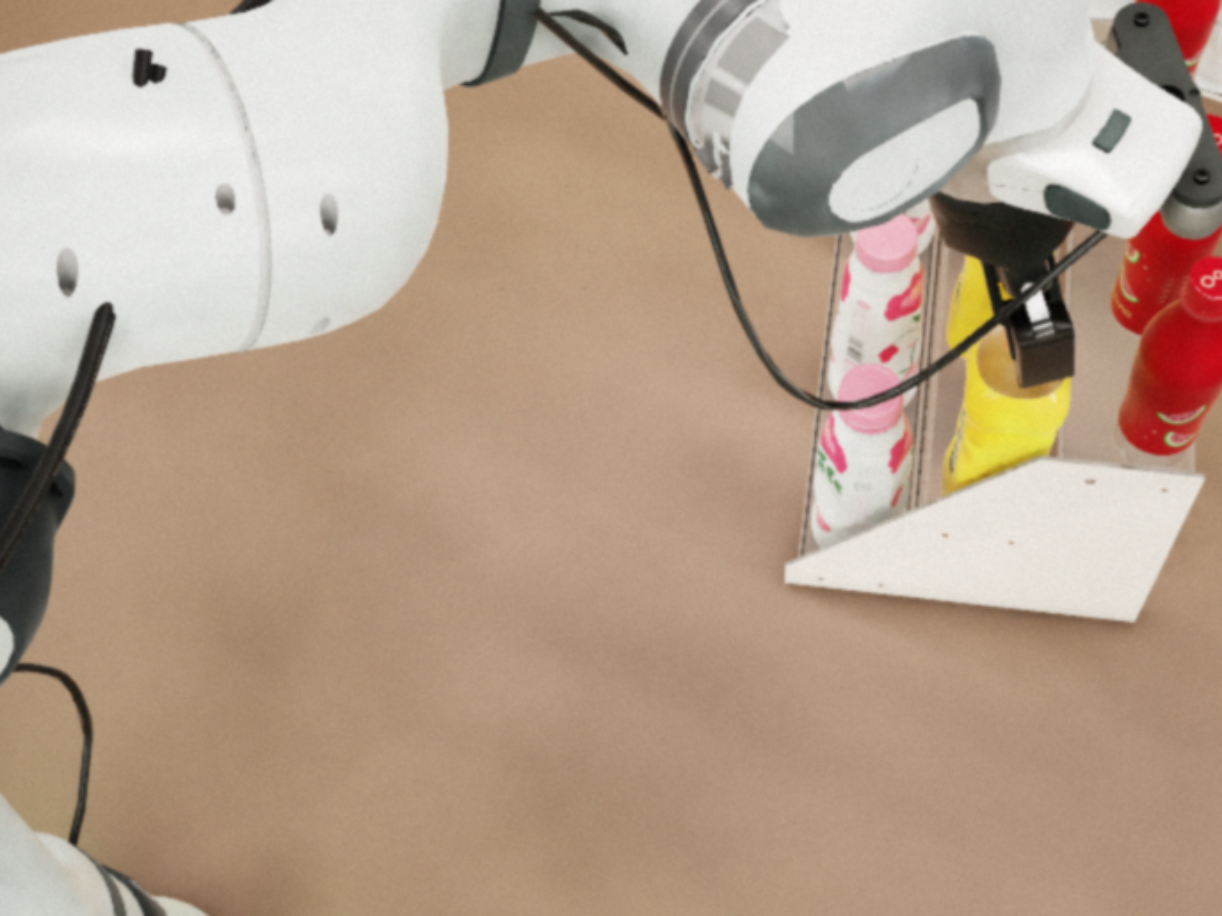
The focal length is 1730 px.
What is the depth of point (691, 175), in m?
0.763
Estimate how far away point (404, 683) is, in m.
1.217
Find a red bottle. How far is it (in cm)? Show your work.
Pixel: (1169, 399)
Edges: (1133, 363), (1218, 395)
Apparent size = sqrt((1218 - 1133)**2 + (395 - 363)**2) = 91 px
Actual size ~ 4.8 cm
Depth = focal length * actual size / apparent size = 1730 * 4.8 / 91 = 91.3 cm
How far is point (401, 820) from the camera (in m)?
1.169
